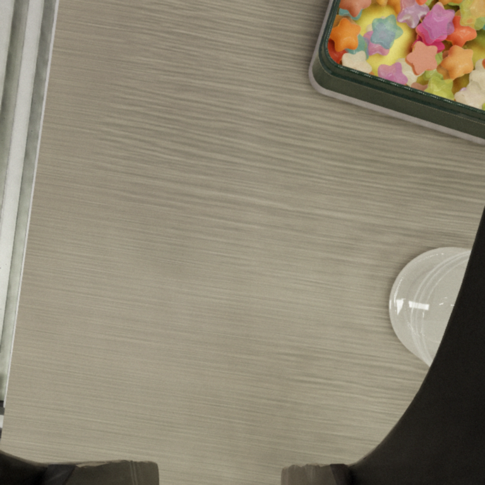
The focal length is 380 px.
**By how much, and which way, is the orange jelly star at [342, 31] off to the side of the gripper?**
6.9 centimeters to the right.

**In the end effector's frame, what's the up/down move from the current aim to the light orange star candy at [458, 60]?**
14.2 centimeters up.

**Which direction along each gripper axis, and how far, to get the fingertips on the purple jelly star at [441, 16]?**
13.1 centimeters to the right, 17.0 centimeters up, 17.1 centimeters forward.

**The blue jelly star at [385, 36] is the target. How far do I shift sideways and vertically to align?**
9.6 centimeters to the right, 15.7 centimeters up.

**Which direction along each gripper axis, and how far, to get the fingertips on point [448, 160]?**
15.0 centimeters to the right, 8.2 centimeters up, 17.9 centimeters forward.

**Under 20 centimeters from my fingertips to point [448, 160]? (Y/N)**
N.

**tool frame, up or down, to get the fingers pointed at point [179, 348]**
Down.

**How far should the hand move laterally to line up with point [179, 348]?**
3.8 centimeters to the left.

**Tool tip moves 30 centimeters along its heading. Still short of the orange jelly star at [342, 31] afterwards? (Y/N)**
N.

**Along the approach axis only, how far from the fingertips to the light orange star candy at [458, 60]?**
Roughly 16.7 centimeters.

